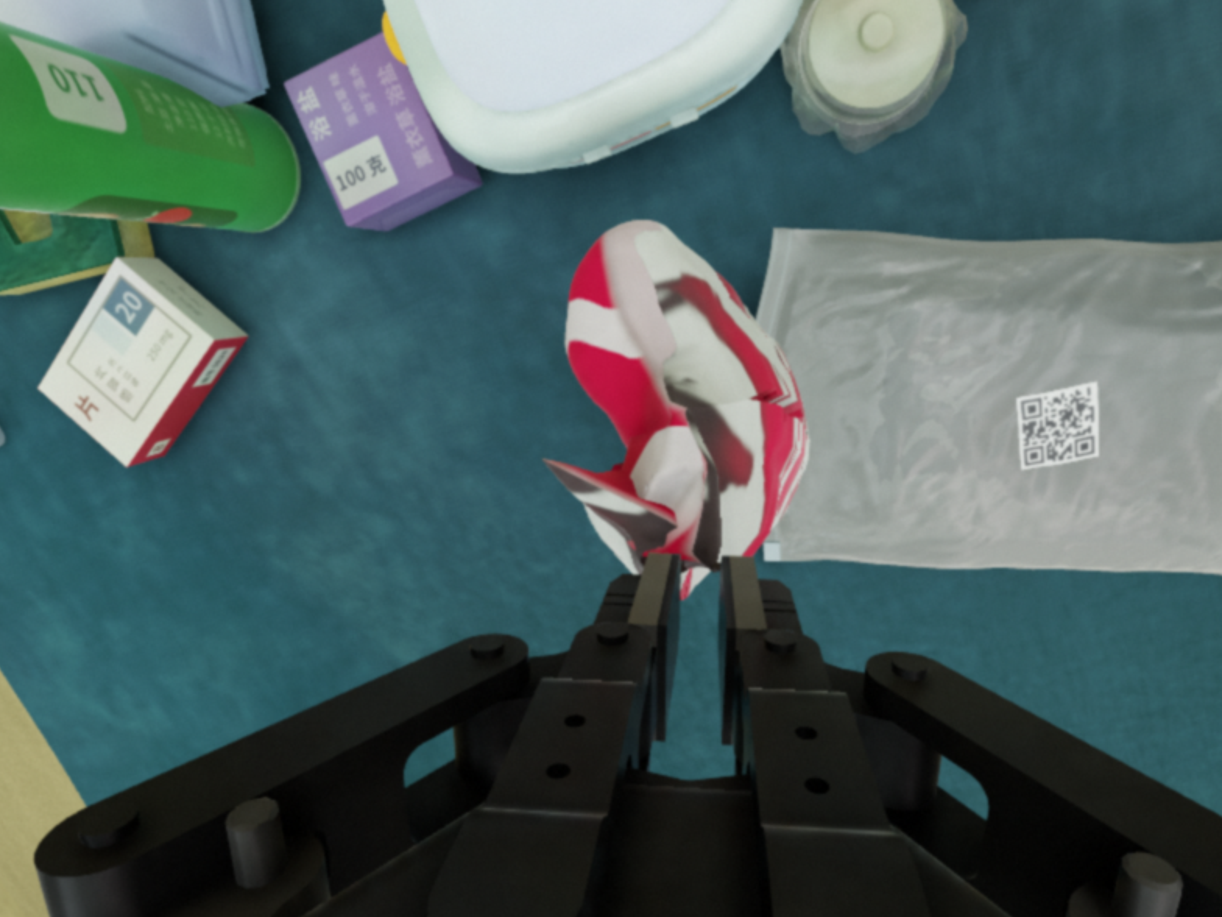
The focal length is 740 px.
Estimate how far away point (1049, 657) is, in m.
0.450
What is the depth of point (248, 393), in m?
0.466
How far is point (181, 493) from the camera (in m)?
0.493
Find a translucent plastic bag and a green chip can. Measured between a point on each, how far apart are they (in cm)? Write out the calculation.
Translucent plastic bag: pixel (1171, 415), depth ~ 34.8 cm
Green chip can: pixel (94, 130), depth ~ 29.1 cm
Offset across the image ~ 47.7 cm
Depth offset = 34.8 - 29.1 = 5.7 cm
Distance = sqrt(offset across the image**2 + depth offset**2) = sqrt(47.7**2 + 5.7**2) = 48.0 cm
